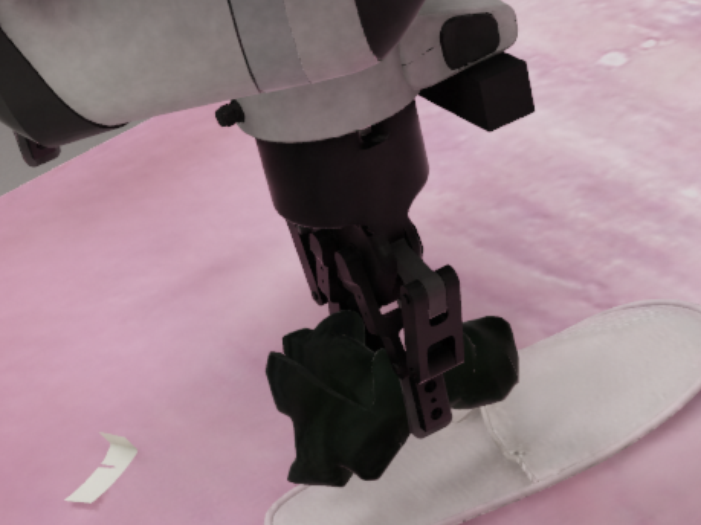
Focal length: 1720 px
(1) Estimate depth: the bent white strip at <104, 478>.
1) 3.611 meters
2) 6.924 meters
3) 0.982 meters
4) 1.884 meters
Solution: 3
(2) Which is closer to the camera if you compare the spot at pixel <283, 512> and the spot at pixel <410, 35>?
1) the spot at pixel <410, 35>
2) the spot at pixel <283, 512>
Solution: 1
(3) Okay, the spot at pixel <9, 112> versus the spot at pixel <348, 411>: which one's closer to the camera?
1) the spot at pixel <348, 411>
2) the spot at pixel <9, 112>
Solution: 2
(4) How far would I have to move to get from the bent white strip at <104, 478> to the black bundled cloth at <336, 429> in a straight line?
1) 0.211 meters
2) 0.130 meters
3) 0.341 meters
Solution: 1
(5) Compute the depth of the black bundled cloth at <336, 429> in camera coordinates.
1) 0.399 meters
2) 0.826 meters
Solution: 2
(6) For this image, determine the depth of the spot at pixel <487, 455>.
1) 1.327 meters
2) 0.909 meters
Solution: 2
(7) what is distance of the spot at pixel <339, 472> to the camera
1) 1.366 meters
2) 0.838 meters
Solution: 2
